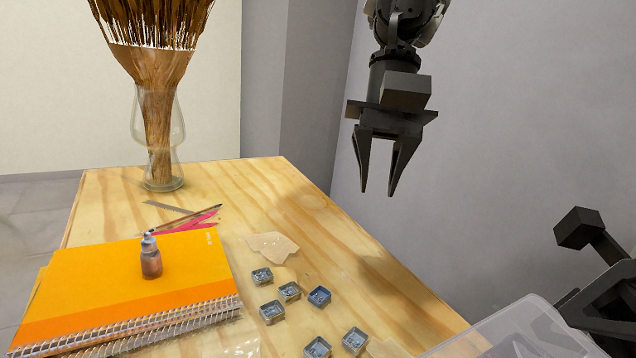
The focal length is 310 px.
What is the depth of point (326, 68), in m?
2.069
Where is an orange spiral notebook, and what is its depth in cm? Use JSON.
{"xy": [86, 316], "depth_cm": 30.1}
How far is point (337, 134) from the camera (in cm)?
232.9
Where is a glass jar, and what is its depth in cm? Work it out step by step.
Position in the image: (164, 172)
Opposite edges: (157, 87), (157, 191)
Size in pixels = 191 - 87 = 104 px
Real size ≈ 18.8 cm
Depth = focal length · real size / size in pixels = 310 · 18.8 / 104 = 56.0 cm
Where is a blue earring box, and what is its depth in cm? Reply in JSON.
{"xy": [314, 296], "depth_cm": 38.5}
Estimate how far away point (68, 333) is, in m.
0.282
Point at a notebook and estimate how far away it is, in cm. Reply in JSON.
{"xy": [169, 331], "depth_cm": 31.1}
